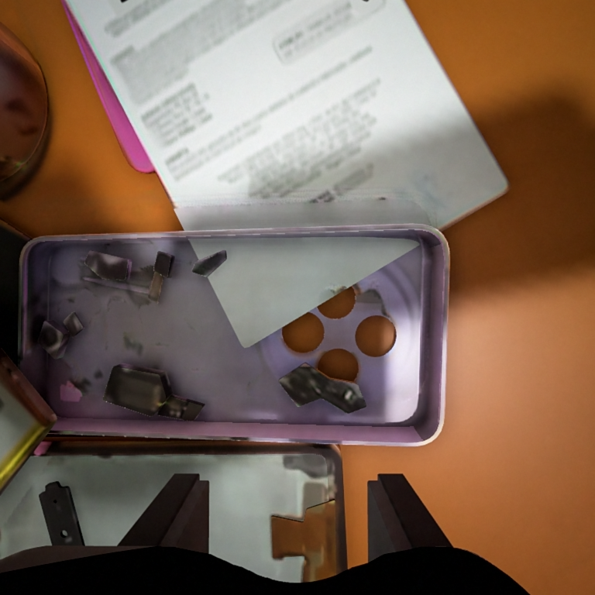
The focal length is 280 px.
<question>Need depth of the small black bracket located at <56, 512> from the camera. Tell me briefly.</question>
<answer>0.127 metres, roughly.</answer>
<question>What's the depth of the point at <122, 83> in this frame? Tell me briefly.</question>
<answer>The point at <122, 83> sits about 0.122 metres away.</answer>
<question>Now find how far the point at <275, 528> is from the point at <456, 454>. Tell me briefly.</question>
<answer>Roughly 0.084 metres in a straight line.</answer>
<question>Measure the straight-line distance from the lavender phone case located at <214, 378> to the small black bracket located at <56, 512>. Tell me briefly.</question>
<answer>~0.096 metres</answer>
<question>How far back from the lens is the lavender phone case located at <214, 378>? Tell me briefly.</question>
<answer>Around 0.124 metres.</answer>
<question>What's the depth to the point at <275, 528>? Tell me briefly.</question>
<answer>Maybe 0.119 metres.</answer>
